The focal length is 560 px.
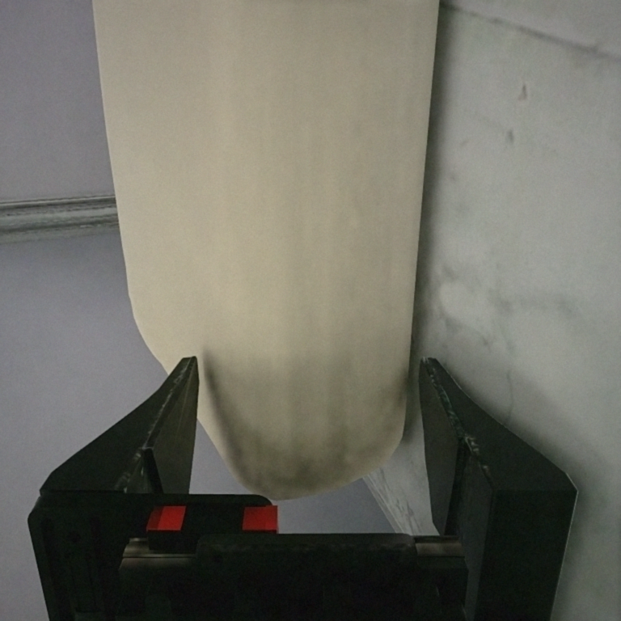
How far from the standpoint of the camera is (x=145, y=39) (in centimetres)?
21.9

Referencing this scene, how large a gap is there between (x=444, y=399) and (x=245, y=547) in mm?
85

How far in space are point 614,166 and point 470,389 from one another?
8.9 cm

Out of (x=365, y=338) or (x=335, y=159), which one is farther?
(x=365, y=338)

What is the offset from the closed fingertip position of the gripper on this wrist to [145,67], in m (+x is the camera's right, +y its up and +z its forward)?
(-0.066, 0.129, 0.007)

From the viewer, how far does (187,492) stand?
19.7 cm

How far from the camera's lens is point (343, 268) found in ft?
0.58

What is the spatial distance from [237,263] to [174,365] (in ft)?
0.35

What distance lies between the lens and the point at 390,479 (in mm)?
255

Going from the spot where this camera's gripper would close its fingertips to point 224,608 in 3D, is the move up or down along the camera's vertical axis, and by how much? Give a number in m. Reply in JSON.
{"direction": "down", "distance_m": 0.036}

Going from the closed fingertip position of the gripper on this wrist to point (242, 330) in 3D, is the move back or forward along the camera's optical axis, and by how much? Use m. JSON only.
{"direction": "back", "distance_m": 0.037}

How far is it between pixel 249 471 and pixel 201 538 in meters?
0.07

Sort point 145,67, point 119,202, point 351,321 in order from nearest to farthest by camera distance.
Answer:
1. point 351,321
2. point 145,67
3. point 119,202

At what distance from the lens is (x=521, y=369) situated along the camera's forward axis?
17.3 cm

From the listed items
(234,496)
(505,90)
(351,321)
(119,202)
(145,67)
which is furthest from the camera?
(119,202)

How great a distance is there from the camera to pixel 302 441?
0.19 meters

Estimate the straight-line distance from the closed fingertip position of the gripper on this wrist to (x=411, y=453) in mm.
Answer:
54

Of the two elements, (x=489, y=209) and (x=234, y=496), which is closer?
(x=234, y=496)

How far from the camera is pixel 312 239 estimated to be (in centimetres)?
16.9

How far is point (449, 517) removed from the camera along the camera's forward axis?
0.581ft

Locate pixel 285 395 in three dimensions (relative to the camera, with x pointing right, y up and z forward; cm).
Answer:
(-0.8, -2.8, 18.6)

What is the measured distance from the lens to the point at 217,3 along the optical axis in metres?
0.15

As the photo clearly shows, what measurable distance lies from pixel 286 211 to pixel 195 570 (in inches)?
3.83

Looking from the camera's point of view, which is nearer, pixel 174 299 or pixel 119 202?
pixel 174 299

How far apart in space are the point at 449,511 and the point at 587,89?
0.413 feet

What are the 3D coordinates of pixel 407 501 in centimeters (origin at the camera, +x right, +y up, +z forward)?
(4.2, -8.4, 24.5)

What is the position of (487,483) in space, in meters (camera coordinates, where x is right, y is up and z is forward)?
(0.046, -0.045, 0.146)
